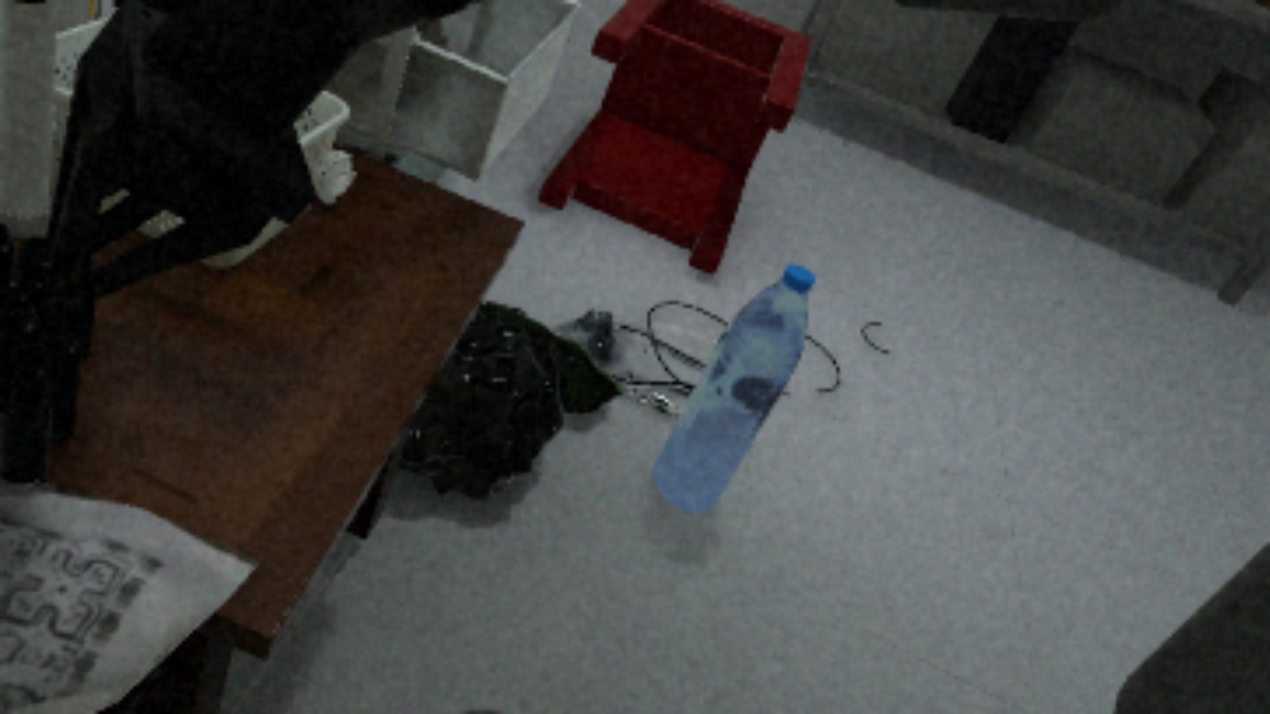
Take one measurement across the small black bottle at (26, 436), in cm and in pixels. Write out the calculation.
Actual span ≈ 4.3 cm
Endpoints: (26, 385), (26, 482)
Span in pixels = 482 - 385 = 97 px
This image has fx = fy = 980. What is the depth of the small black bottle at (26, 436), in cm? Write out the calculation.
Distance from the camera = focal length × actual span / span in pixels = 980 × 4.3 / 97 = 43.4 cm
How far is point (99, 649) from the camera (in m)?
0.372
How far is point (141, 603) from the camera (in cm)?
38.8
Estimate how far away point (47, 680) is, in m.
0.361
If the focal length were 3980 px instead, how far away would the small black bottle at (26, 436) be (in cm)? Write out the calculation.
Distance from the camera = focal length × actual span / span in pixels = 3980 × 4.3 / 97 = 176.4 cm
